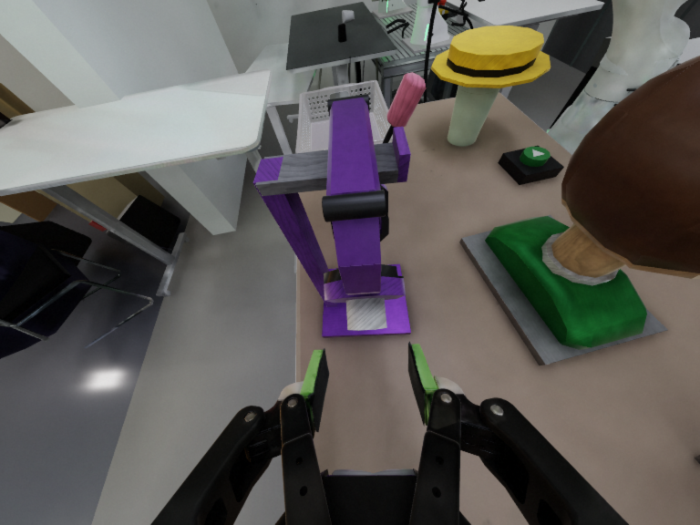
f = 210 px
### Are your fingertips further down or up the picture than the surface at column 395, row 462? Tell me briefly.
In the picture, the fingertips appear further up.

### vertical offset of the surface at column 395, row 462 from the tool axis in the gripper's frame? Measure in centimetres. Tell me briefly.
Move 17 cm down.

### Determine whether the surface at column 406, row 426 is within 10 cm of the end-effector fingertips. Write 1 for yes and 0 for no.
0

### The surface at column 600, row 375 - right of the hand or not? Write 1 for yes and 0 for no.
1

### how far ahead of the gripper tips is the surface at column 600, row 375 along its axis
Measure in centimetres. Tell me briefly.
10 cm along the approach axis.

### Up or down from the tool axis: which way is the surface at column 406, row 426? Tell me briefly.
Move the gripper down.

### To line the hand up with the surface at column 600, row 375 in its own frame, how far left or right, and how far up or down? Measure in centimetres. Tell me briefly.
Move 28 cm right and 9 cm down.

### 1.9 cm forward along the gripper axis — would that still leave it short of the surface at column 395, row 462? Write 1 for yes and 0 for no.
1

